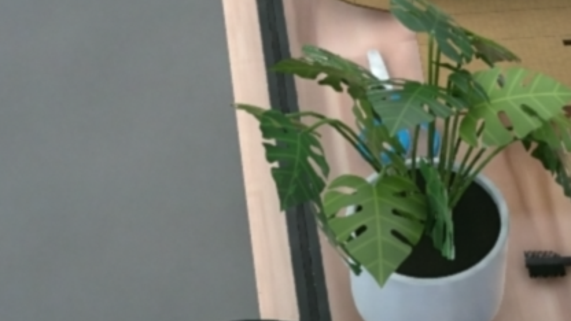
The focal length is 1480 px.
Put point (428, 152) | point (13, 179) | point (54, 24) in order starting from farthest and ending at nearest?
point (54, 24) > point (13, 179) > point (428, 152)

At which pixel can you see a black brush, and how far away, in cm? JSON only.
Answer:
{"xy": [540, 261], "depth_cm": 94.0}

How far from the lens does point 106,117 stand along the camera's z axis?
2209 mm

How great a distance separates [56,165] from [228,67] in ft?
1.005

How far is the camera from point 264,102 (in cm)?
105.8

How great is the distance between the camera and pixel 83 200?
2.105 m

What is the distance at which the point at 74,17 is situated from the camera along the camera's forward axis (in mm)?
2359

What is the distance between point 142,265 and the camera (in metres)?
2.021

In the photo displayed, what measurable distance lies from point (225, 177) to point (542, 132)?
53.75 inches

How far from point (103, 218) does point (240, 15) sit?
3.298 ft

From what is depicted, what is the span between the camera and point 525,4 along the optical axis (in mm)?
1100

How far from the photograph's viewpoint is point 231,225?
2056mm

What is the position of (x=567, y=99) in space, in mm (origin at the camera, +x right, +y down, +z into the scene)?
(146, -32, 767)

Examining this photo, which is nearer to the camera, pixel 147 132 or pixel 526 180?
pixel 526 180

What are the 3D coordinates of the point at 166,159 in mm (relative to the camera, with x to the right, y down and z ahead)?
(-172, -1, 2145)

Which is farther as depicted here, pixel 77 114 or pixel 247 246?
pixel 77 114

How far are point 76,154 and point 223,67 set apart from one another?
0.876 feet

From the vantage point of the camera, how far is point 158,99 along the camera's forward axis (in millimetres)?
2226

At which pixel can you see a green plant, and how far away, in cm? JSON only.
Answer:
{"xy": [413, 264], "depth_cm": 85.0}
